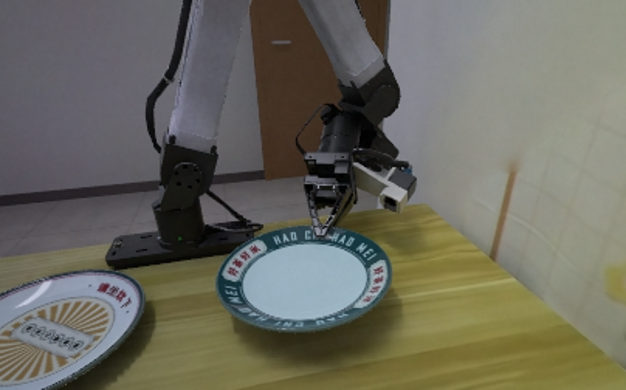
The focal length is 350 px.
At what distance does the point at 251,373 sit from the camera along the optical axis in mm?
301

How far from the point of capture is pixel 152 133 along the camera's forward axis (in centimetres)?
48.6

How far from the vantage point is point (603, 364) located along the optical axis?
0.989 ft

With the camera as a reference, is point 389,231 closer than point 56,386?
No

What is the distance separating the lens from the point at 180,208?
1.457ft

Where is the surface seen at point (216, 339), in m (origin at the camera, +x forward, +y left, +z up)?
(0.341, 0.099, -0.151)

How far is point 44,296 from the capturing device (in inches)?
15.30

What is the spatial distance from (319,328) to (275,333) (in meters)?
0.084

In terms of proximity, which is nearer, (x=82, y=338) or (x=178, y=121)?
(x=82, y=338)

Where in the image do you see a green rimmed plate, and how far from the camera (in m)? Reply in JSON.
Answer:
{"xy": [318, 271], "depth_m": 0.389}

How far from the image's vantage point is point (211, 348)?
1.082 ft

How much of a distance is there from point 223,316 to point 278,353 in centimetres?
8.5

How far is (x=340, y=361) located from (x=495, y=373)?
0.459 ft

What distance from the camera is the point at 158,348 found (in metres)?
0.331

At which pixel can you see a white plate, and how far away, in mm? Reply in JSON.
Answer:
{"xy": [10, 348], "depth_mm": 326}

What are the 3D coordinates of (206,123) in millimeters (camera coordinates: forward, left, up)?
(434, 129, 84)

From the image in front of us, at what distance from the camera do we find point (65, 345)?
32.8 centimetres

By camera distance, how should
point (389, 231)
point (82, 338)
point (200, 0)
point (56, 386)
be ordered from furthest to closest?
1. point (389, 231)
2. point (200, 0)
3. point (82, 338)
4. point (56, 386)

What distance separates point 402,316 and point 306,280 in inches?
4.43
